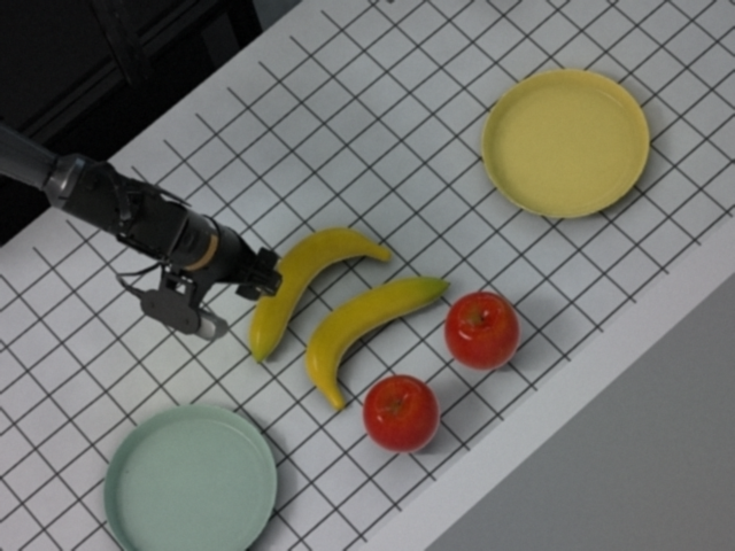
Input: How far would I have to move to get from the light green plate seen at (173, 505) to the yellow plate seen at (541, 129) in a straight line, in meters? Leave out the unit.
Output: 0.58
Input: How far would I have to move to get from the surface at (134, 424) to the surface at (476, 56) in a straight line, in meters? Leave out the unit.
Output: 0.57
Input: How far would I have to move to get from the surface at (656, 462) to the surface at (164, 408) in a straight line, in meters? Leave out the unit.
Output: 0.82
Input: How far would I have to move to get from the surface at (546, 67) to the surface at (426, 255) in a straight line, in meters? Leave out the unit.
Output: 0.27
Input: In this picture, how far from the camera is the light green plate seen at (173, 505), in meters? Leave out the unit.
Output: 2.19
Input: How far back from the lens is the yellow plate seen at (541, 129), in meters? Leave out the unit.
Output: 2.31
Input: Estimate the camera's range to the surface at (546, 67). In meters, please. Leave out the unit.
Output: 2.35
